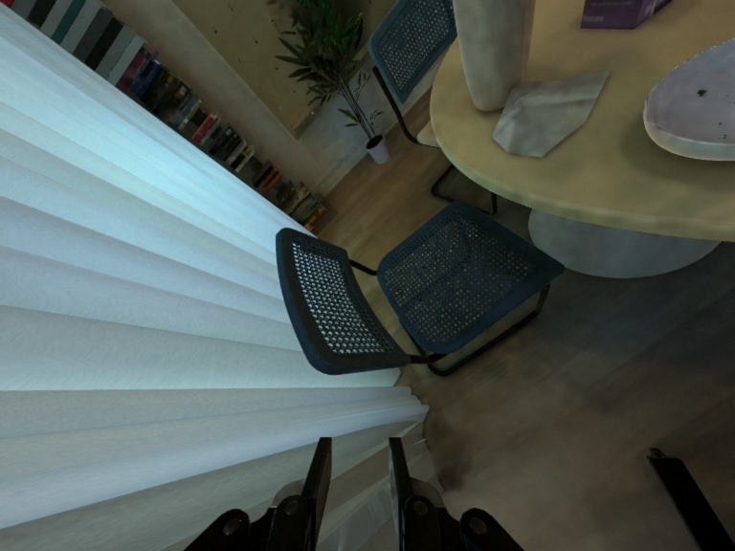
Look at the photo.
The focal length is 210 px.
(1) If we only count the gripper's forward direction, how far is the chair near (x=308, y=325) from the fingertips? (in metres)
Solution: Roughly 0.275 m ahead of the tips.
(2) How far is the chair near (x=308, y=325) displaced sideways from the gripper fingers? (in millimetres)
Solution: Maybe 107 mm left.
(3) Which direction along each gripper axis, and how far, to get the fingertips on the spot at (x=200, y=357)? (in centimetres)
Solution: It's 30.3 cm left, 2.5 cm down and 27.0 cm forward.
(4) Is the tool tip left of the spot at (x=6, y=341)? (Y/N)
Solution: N.
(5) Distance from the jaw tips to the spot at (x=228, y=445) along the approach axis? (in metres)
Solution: That'd be 0.197 m.
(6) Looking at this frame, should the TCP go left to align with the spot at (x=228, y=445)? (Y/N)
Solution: Y.
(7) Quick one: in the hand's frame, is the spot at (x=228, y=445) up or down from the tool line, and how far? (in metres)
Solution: The TCP, moving up or down in gripper coordinates to center on the spot at (x=228, y=445), needs to go 0.128 m down.
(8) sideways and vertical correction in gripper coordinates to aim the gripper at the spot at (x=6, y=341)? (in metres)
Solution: To center the spot at (x=6, y=341) on the tool axis, the gripper moves 0.405 m left and 0.038 m up.
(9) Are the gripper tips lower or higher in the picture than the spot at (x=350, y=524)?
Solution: In the picture, the gripper tips appear higher than the spot at (x=350, y=524).
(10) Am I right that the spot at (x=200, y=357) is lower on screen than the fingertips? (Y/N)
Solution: N.
